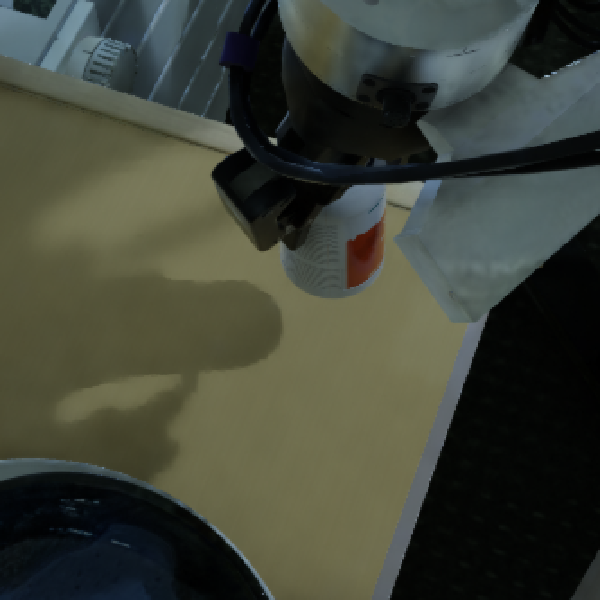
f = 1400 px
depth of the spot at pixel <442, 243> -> 46.2cm
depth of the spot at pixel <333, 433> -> 72.6cm
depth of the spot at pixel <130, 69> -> 99.6cm
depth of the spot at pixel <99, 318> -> 75.8cm
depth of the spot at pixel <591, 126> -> 48.4cm
